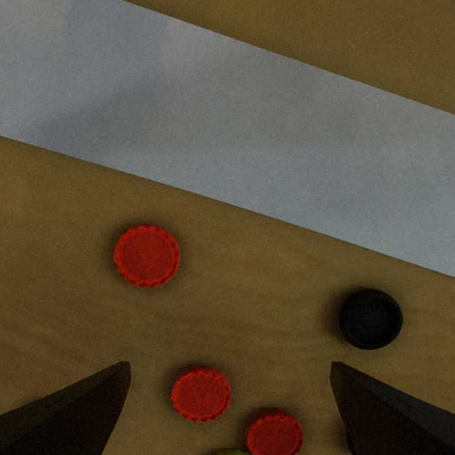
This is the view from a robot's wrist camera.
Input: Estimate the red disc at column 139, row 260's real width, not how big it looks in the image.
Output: 0.033 m.
